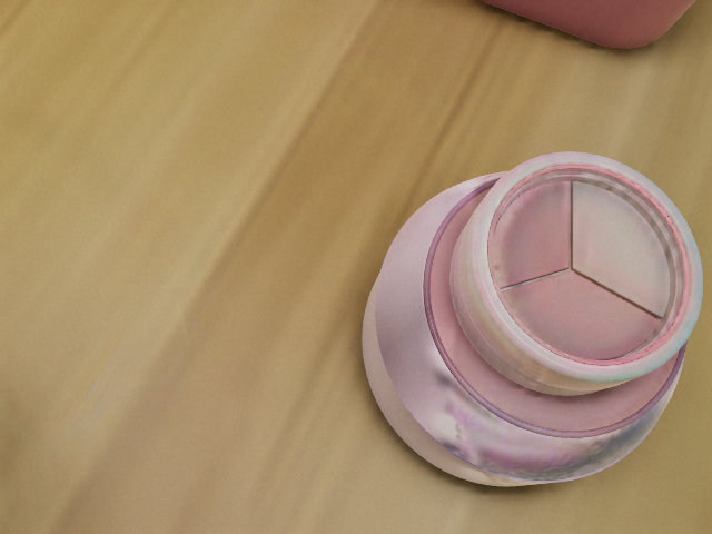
- Tell me the distance from the viewpoint to pixel (x=264, y=68). I need it in cm.
= 24
- In terms of distance from the camera, by what margin does the cushion compact seen at (x=422, y=436) exceed the small round jar seen at (x=570, y=277) (cm)?
= 3
- Guess how far pixel (x=508, y=338) is from the lens. I need it in cm.
= 15
- Looking at this photo, what's the depth of pixel (x=257, y=30) (cm)?
= 24
- What's the camera depth reading for pixel (x=475, y=111) (cm)?
= 24
- Looking at this photo, what's the depth of pixel (x=424, y=0) (cm)?
= 25
